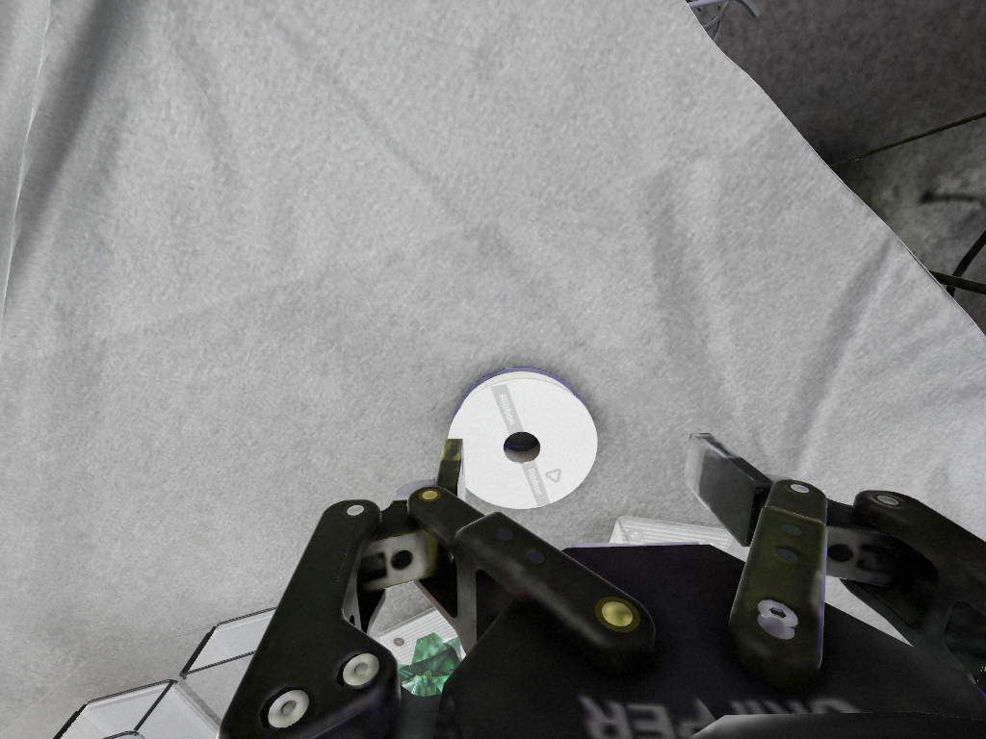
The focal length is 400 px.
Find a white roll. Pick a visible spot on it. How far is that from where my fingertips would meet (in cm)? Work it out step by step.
Where the fingertips would meet: pixel (571, 445), depth ≈ 16.7 cm
White roll: pixel (487, 473), depth ≈ 23.1 cm
Ahead = object depth − fingertip depth = 23.1 − 16.7 = 6.4 cm
Right of the fingertips ≈ -3.5 cm
Down from the fingertips ≈ 2.9 cm
Straight-line distance = √(ahead² + right² + down²) = √(6.4² + (-3.5)² + 2.9²) = 7.8 cm
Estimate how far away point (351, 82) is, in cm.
18.2
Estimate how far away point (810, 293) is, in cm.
21.1
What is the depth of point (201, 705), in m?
0.340
